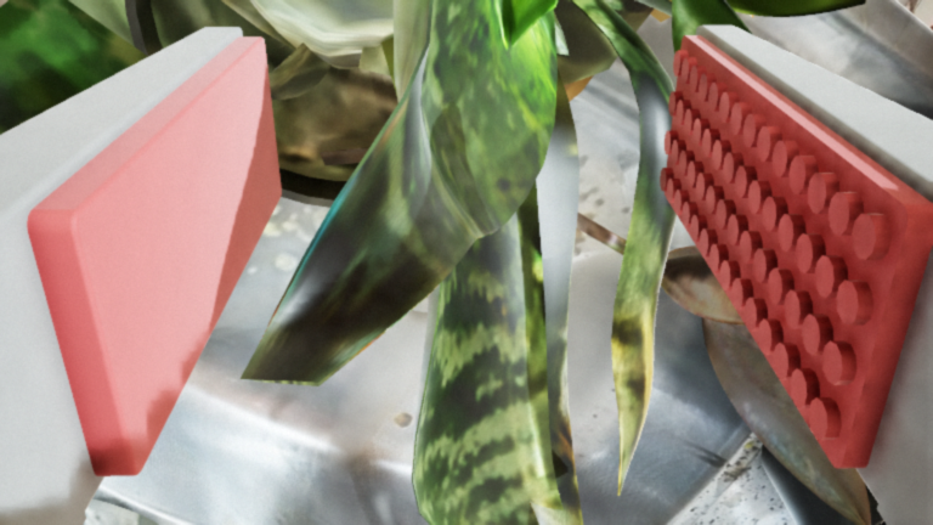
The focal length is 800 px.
In the pointing direction, the distance still to close between the jaws and the surface at (572,220) is 5.1 inches.
The TCP, moving up or down in the tool frame to center on the surface at (572,220), needs to go 2.9 inches down.
Measured against the surface at (837,24) and the surface at (277,85), the gripper tips sit closer to the surface at (277,85).
The sideways correction needed to align the end effector with the surface at (572,220) is 1.4 inches right.
